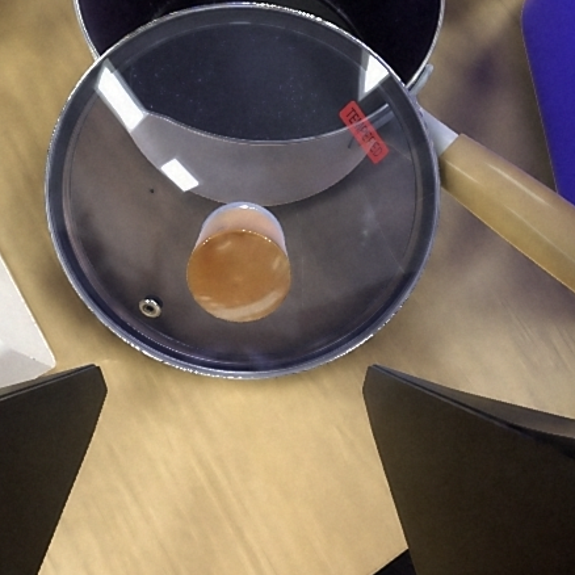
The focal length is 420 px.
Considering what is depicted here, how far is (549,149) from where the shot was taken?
269mm

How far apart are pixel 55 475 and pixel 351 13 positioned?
29.0 centimetres

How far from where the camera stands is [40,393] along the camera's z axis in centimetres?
8.2

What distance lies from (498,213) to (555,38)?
154 millimetres

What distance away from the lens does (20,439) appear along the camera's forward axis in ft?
0.251

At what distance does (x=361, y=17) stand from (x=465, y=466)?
0.271 metres

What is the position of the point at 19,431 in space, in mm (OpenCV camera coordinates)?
(-51, 27, 76)

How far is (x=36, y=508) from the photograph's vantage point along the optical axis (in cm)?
8.3

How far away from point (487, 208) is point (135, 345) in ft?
0.566

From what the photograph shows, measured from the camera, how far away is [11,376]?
18.8cm

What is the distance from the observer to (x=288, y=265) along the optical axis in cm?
14.1

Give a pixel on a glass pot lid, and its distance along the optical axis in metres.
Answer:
[236,250], 0.137 metres

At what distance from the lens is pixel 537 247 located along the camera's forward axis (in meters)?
0.174

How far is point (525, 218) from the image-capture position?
0.565ft

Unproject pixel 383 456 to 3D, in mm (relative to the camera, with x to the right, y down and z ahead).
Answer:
(23, 41, 108)
